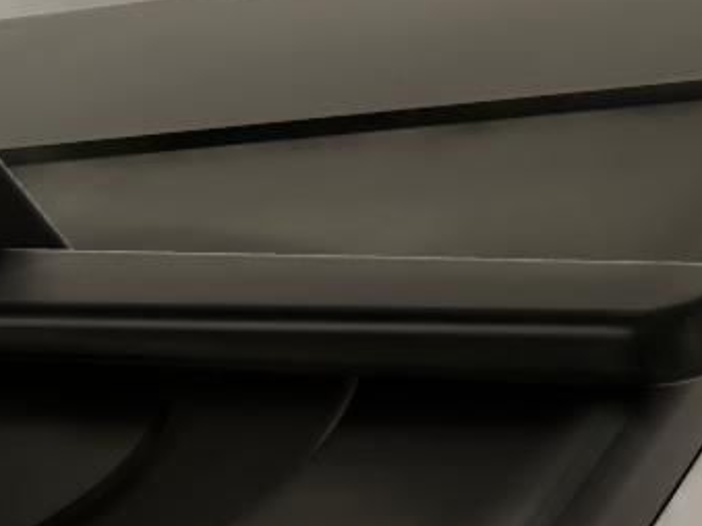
How far away does the surface at <680, 442> sit from the point where this was shot? Tell me briefly.
Answer:
The surface at <680, 442> appears at a camera distance of 264 millimetres.
How far away does the surface at <317, 452> sit from the point where this was shot? Tell me briefly.
Answer:
The surface at <317, 452> appears at a camera distance of 261 millimetres.
How far away does the surface at <123, 394> sit from the point where this was shot? Tell me briefly.
Answer:
The surface at <123, 394> appears at a camera distance of 288 millimetres.
How far away does the surface at <638, 100> sit from the point where this was shot? Tell me briefly.
Answer:
The surface at <638, 100> appears at a camera distance of 342 millimetres.
How far away does the surface at <197, 249> sit from the point where this was shot? Tell me briefly.
Answer:
The surface at <197, 249> appears at a camera distance of 326 millimetres.
How far away does the surface at <75, 168> sit from the point where this was shot? Tell me briefly.
Answer:
The surface at <75, 168> appears at a camera distance of 369 millimetres.
From where this photo was taken, how far away is the surface at <572, 40>? Tell me briefly.
Answer:
The surface at <572, 40> appears at a camera distance of 367 millimetres.
